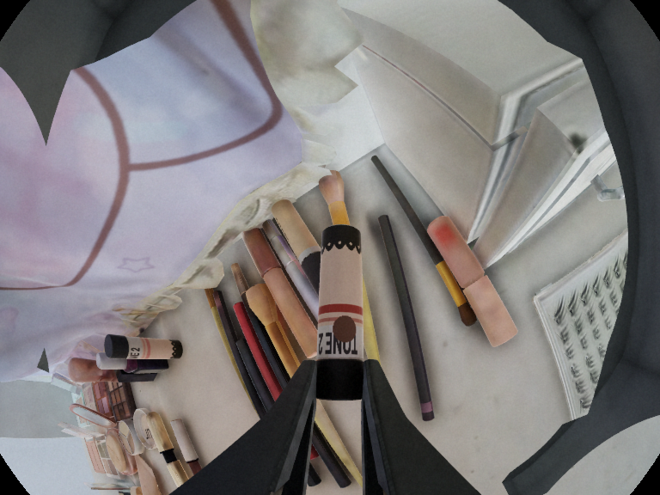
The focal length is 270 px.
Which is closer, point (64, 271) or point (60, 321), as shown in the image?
point (64, 271)

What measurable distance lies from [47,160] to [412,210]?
0.663 ft

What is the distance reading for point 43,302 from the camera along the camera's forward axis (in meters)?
0.130

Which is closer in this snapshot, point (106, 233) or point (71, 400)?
point (106, 233)

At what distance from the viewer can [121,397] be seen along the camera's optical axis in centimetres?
22.4

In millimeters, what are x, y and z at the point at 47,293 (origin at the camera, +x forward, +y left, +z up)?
(126, 226, -37)

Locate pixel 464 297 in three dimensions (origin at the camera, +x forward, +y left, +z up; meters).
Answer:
(0.138, -0.076, -0.029)

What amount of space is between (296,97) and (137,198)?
10.1cm

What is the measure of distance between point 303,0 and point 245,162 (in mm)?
115

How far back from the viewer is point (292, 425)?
0.184 ft

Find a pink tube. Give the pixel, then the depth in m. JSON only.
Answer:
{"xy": [466, 275], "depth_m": 0.132}

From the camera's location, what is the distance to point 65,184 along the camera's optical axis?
79 millimetres

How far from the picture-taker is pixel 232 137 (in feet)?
0.397

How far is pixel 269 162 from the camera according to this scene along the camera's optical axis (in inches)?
6.07

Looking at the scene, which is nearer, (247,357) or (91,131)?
(91,131)

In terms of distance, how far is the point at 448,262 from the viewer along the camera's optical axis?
142 millimetres

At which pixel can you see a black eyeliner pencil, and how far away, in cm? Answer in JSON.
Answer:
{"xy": [406, 313], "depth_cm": 14.7}

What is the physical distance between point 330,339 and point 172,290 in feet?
0.499

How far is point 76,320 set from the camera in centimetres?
16.8
